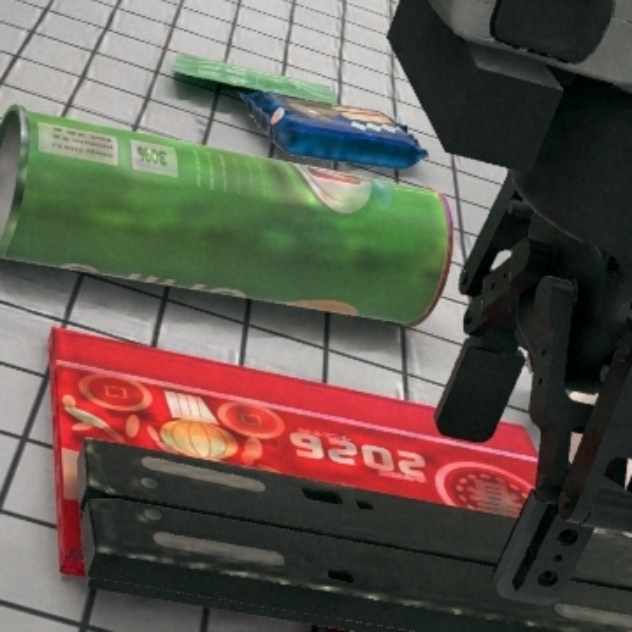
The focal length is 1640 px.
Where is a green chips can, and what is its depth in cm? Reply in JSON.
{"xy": [213, 241], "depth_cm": 70.0}
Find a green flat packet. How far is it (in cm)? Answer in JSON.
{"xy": [211, 72], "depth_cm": 95.5}
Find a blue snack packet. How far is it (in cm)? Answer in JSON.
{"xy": [301, 125], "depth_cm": 91.3}
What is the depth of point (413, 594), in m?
0.540
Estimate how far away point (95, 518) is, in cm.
52.0
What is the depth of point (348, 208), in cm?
72.4
